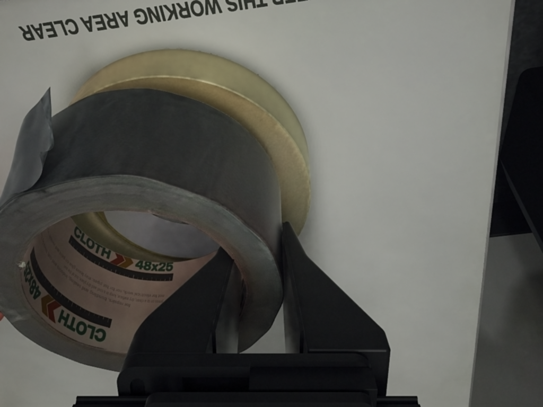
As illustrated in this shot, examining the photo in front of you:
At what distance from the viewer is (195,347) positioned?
13.6 cm

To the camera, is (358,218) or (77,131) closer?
(77,131)

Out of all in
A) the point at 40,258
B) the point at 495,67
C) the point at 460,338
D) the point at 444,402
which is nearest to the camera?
the point at 40,258

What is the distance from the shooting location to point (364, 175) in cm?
26.4

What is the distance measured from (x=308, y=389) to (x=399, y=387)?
27.8cm

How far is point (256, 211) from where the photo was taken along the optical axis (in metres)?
0.178

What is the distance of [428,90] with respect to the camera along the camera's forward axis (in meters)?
0.234

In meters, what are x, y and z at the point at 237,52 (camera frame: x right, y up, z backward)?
(-0.014, 0.062, -0.226)

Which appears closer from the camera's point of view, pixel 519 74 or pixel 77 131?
pixel 77 131

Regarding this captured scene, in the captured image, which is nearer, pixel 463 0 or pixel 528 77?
pixel 463 0

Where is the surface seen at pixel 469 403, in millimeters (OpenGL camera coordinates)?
(139, -140, -387)

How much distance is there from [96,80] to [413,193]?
0.506 feet

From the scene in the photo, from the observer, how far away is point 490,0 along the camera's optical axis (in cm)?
20.9

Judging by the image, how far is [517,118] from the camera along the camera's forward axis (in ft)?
3.370

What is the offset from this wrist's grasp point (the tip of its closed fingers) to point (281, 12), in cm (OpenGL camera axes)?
(0.7, 8.7, -0.5)

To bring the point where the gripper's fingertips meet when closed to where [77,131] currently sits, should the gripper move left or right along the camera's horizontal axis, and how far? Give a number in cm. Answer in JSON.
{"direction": "left", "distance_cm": 5.9}

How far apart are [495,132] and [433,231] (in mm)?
62

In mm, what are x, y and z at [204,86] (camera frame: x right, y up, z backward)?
(-25, 44, -208)

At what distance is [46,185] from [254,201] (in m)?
0.063

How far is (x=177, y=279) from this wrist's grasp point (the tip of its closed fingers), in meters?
0.054

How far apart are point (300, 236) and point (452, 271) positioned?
0.288ft

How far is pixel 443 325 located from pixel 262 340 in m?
0.111

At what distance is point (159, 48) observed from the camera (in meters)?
0.226

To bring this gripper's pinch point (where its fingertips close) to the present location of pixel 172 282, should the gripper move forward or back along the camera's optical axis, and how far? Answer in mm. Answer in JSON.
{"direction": "forward", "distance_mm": 31}

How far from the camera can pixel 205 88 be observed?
20.9 cm

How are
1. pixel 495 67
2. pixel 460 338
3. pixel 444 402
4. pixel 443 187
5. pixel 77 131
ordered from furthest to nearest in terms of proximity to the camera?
1. pixel 444 402
2. pixel 460 338
3. pixel 443 187
4. pixel 495 67
5. pixel 77 131

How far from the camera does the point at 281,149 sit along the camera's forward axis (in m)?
0.225
